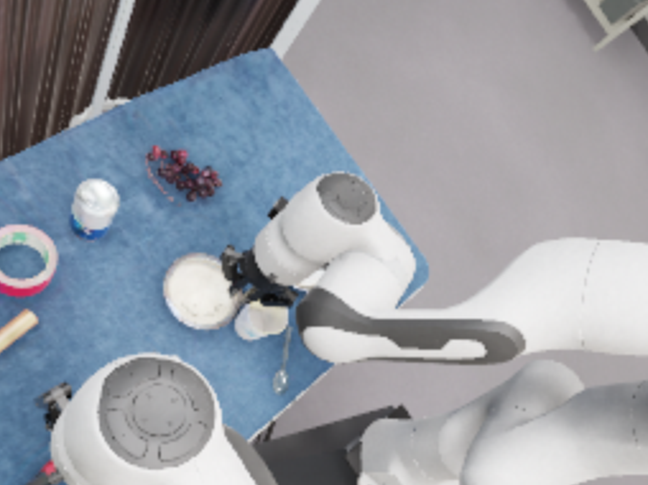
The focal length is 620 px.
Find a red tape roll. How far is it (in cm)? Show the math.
Pixel: (44, 279)
Opposite edges: (19, 224), (19, 295)
Span in pixels = 295 − 224 = 71 px
Actual span ≈ 10.7 cm
Distance = focal length × actual span ÷ span in pixels = 620 × 10.7 ÷ 71 = 93.4 cm
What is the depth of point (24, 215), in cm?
98.1
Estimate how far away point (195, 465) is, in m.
0.365
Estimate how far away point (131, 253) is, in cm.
104.5
